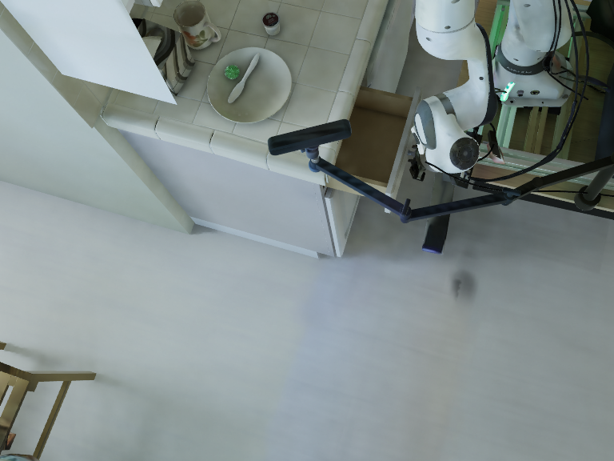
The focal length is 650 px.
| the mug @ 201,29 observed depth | 1.7 metres |
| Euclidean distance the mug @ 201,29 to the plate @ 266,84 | 0.2 metres |
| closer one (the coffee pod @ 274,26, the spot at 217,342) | the coffee pod @ 274,26 |
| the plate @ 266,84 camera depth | 1.7 metres |
